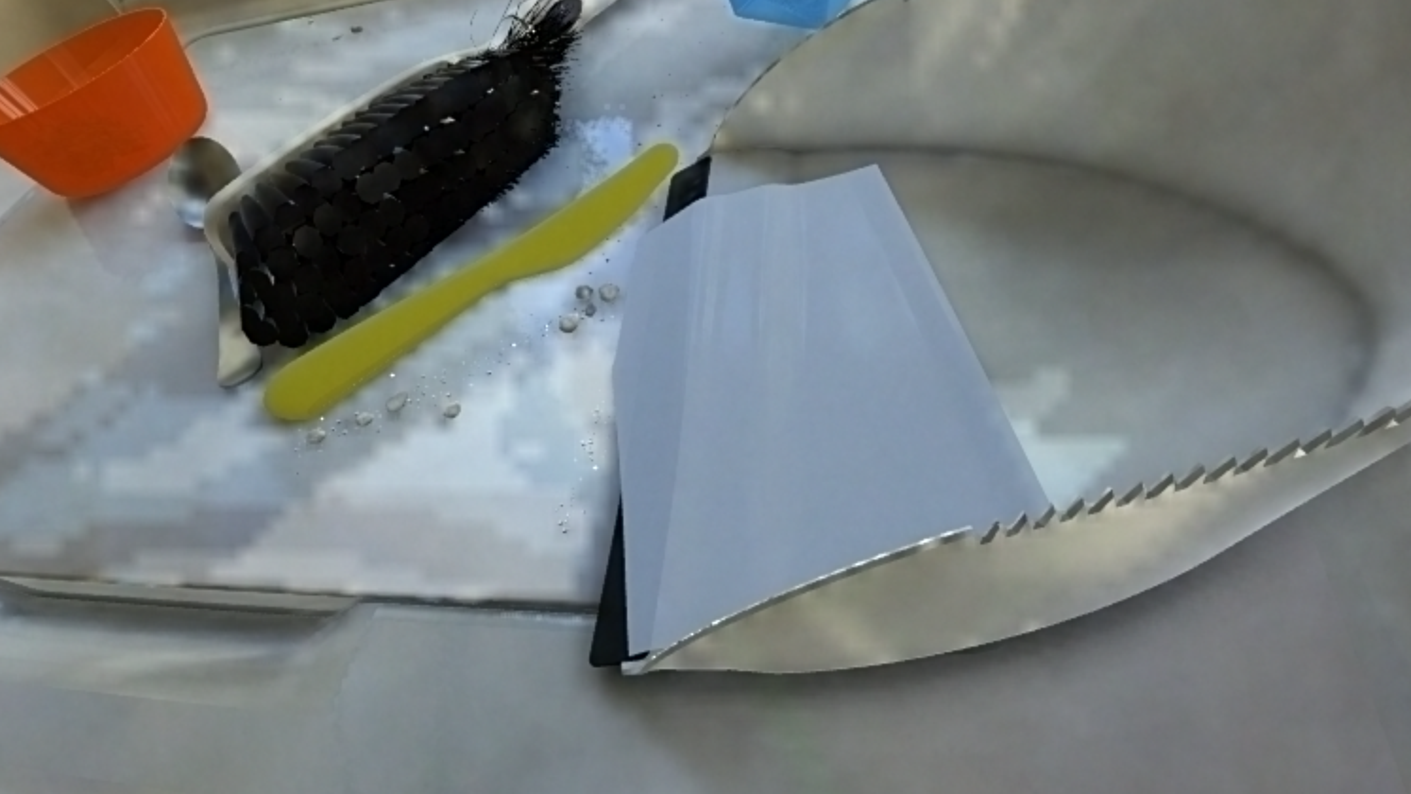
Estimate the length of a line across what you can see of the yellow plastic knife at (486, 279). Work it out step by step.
Real span ~ 17.0 cm
Edge pixels: (268, 410), (674, 167)
Span in pixels = sqrt((674 - 268)**2 + (410 - 167)**2) = 473 px
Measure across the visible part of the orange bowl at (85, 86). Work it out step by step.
Real span ~ 10.4 cm
Edge pixels: (0, 158), (188, 64)
Span in pixels = sqrt((188 - 0)**2 + (158 - 64)**2) = 210 px
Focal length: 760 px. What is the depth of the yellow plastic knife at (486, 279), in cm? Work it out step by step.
Distance from the camera = focal length * real span / span in pixels = 760 * 17.0 / 473 = 27.3 cm
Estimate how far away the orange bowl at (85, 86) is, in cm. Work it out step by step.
Distance from the camera = focal length * real span / span in pixels = 760 * 10.4 / 210 = 37.6 cm
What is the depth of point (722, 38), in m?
0.353
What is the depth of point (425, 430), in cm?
24.4
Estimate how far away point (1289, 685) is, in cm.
15.1
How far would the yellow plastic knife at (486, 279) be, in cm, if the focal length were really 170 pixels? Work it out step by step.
Distance from the camera = focal length * real span / span in pixels = 170 * 17.0 / 473 = 6.1 cm
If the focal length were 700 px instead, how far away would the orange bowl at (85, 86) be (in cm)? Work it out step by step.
Distance from the camera = focal length * real span / span in pixels = 700 * 10.4 / 210 = 34.7 cm
